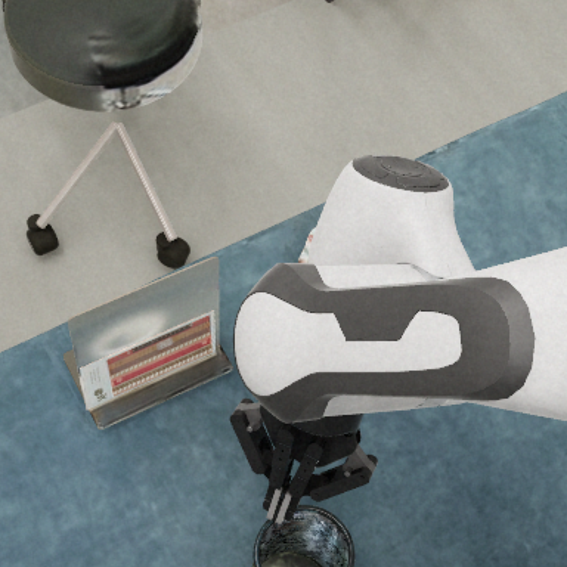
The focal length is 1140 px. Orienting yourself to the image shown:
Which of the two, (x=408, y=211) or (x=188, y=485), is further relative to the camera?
(x=188, y=485)

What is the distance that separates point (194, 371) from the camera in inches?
46.09

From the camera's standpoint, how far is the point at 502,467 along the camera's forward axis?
114.0 cm

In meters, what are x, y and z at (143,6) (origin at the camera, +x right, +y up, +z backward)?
(-0.215, 0.426, -1.748)

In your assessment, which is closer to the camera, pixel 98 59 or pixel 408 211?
pixel 408 211

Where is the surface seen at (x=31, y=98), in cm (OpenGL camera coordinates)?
(-49.2, 36.3, -224.2)

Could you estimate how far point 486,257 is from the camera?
1.256m

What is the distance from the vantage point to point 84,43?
67.20 inches

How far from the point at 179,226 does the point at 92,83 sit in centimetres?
48.8

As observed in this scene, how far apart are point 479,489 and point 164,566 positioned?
12.33 inches

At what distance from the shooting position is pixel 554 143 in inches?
52.63

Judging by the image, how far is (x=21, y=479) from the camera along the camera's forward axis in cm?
111.1

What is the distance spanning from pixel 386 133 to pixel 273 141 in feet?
0.738

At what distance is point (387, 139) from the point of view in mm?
2241

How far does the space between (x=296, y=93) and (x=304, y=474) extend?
4.794 feet

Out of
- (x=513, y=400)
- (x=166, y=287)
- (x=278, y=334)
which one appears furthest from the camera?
(x=166, y=287)

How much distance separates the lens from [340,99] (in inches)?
89.85

